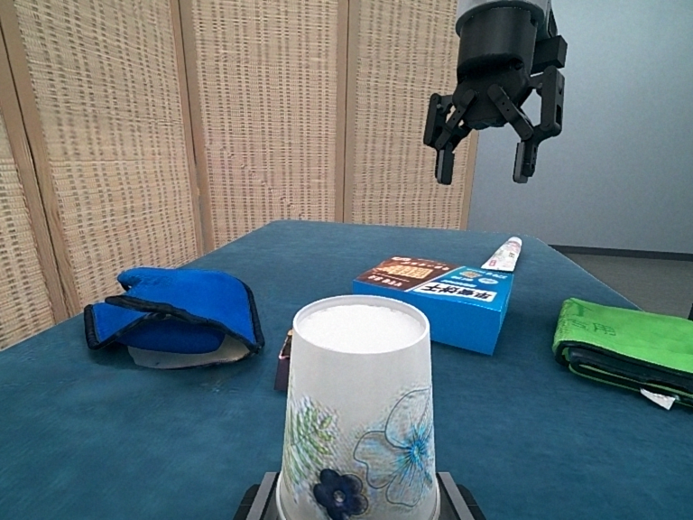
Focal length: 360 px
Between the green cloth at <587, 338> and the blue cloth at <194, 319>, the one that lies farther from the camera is the green cloth.
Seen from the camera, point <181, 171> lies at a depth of 43 inches.
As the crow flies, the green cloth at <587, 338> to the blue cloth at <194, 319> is 14 inches.
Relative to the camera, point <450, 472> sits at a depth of 9 inches.
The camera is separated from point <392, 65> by 49 inches.
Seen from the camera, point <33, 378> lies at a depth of 12 inches.
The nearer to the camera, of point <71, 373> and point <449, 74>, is point <71, 373>.
